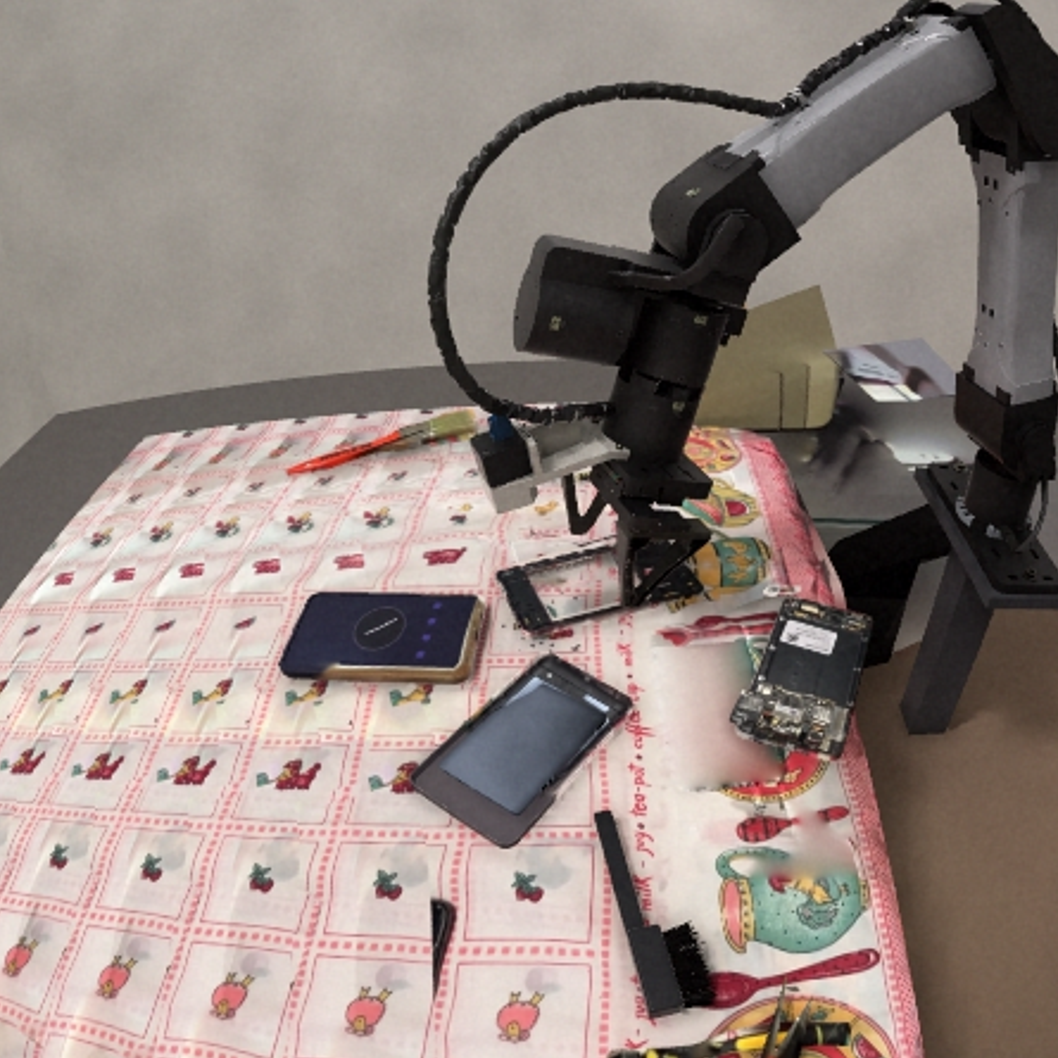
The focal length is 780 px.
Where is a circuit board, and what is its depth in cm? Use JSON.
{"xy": [788, 714], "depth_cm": 50.5}
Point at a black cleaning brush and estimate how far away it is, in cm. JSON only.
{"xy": [669, 971], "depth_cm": 37.3}
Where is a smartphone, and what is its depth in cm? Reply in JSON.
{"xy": [379, 635], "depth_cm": 57.0}
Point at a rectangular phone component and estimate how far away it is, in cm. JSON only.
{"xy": [514, 771], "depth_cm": 47.9}
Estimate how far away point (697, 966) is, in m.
0.376
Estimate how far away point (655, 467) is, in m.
0.489
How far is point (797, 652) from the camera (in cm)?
55.4
